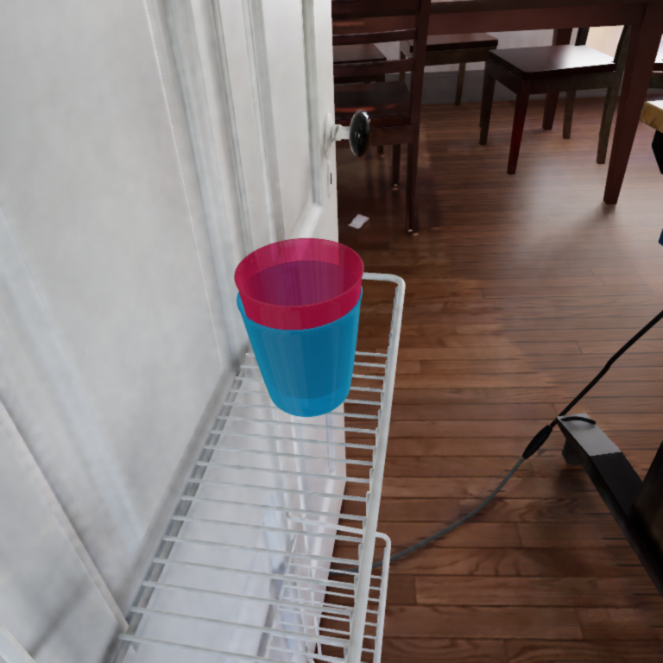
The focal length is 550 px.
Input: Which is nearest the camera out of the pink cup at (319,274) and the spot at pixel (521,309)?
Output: Closer: the pink cup at (319,274)
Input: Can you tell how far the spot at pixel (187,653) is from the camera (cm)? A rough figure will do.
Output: I'd estimate 37 cm.
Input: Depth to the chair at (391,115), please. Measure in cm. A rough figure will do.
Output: Around 193 cm.
